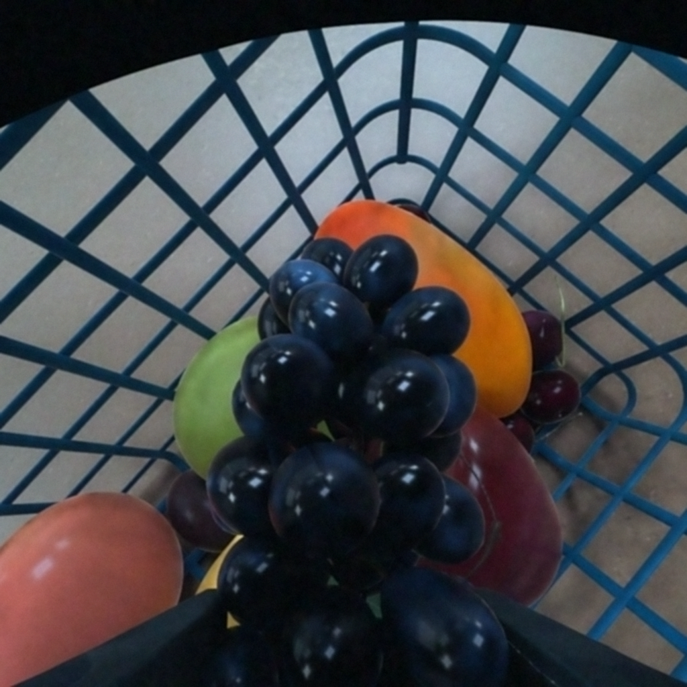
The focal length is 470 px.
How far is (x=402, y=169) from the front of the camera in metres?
0.25

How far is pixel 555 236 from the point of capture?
23.9cm

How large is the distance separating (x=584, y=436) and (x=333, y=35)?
0.803 feet

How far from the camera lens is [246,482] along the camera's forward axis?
3.02 inches

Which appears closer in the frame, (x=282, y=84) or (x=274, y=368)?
(x=274, y=368)

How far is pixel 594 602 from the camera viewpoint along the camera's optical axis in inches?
8.66

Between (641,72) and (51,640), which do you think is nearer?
(51,640)

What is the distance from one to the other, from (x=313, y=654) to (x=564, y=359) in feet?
0.57

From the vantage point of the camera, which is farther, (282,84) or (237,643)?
(282,84)

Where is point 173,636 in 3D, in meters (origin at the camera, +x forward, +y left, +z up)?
(0.074, 0.026, -0.045)

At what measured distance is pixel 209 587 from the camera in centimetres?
17.9

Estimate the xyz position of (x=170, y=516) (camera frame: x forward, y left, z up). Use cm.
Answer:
(20.0, 7.3, -7.3)

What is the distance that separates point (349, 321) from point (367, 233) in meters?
0.10

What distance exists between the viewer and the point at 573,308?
23.5 centimetres

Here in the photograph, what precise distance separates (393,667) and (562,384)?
156mm

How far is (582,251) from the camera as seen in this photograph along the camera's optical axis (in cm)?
23.8

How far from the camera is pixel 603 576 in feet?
0.55
